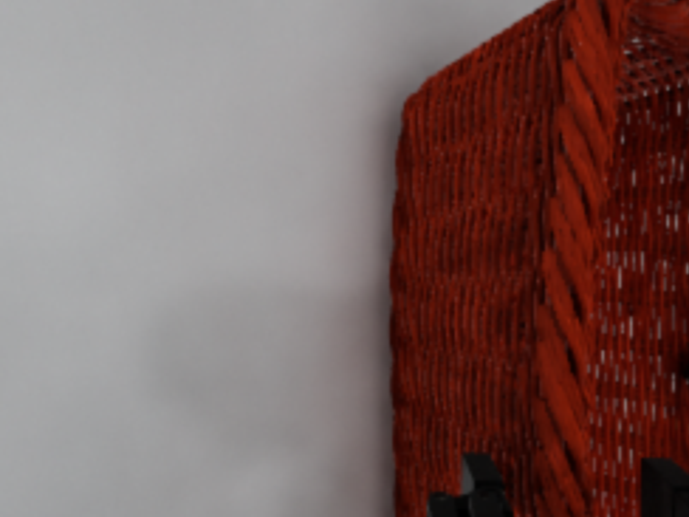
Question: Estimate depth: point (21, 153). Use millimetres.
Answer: 150

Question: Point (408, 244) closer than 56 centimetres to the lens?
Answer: Yes

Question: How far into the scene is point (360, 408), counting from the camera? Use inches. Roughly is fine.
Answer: 10

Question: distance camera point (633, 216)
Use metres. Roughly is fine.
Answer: 0.36

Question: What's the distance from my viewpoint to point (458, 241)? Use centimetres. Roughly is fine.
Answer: 23

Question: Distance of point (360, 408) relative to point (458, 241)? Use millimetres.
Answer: 74

